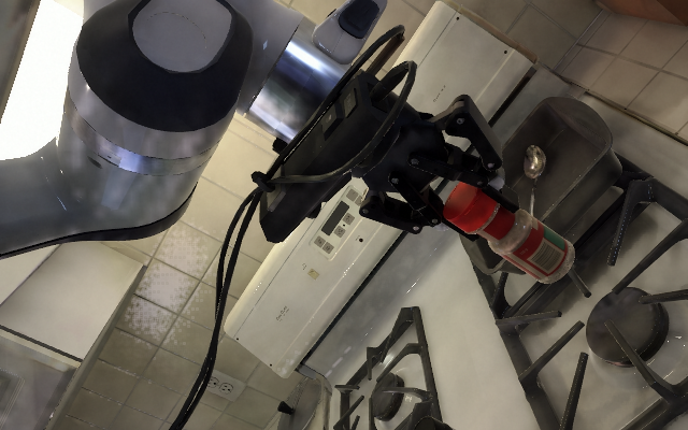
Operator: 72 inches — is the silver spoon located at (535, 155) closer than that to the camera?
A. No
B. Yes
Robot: B.
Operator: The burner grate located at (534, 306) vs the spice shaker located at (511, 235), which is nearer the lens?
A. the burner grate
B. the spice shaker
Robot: B.
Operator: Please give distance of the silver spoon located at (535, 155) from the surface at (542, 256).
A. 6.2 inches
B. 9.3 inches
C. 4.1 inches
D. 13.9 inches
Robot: D.
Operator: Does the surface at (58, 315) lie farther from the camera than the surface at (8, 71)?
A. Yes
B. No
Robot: A.
